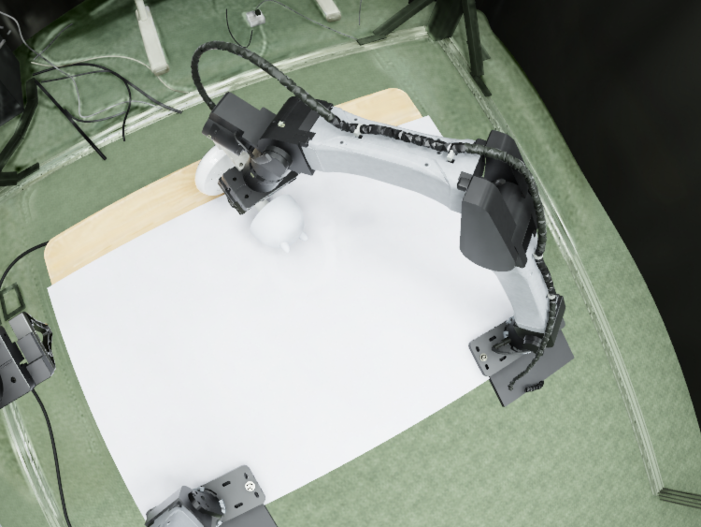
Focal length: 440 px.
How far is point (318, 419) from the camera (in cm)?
68.7
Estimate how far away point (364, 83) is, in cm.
146.7
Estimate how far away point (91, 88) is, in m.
1.300
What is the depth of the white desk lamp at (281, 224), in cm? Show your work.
Real size ≈ 8.8 cm
Edge pixels: (250, 233), (303, 218)
Size in the image = √((303 − 250)² + (233 − 218)²) = 55 px
Distance = focal length × real size ÷ size in the image = 440 × 8.8 ÷ 55 = 70.4 cm
